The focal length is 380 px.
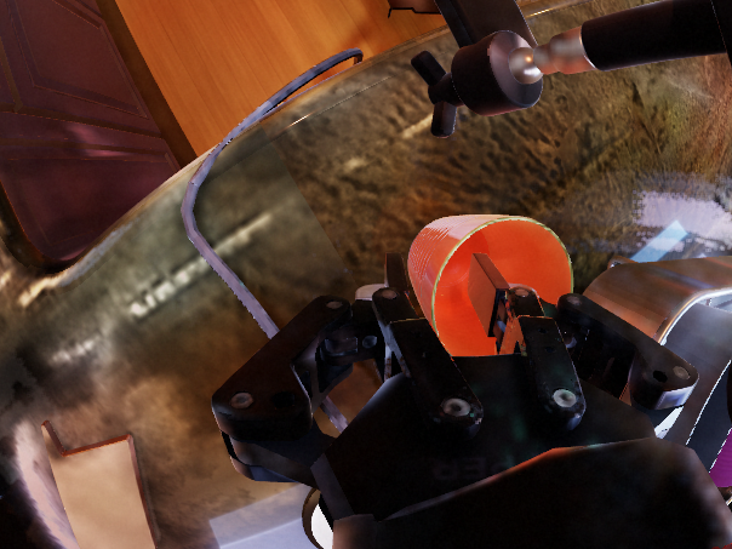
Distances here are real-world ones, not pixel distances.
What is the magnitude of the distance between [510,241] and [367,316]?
12.7 centimetres

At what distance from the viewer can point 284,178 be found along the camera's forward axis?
219 mm

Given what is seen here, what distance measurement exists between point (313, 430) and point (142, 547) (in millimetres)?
381

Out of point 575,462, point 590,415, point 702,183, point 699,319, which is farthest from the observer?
point 702,183

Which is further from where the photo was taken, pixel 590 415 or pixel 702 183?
pixel 702 183

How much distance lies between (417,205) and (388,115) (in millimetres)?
59

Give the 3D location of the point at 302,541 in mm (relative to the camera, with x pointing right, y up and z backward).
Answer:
(-63, -259, -301)

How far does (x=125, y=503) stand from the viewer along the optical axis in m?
0.255

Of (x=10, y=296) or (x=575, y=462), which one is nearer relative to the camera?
(x=575, y=462)

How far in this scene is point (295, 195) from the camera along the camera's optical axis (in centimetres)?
22.2

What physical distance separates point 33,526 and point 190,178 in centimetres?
49.4

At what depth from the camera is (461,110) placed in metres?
0.221

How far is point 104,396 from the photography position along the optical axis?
23.8 cm

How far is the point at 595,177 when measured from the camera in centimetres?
24.5

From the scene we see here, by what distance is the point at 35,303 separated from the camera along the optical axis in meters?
0.212

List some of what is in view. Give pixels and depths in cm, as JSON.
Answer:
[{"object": "long thin strip", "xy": [347, 53], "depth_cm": 23.6}, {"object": "tan board", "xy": [119, 533], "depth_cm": 26.5}]

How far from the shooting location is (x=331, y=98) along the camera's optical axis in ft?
0.690

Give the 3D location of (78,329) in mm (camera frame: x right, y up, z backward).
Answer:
(-213, -40, -222)
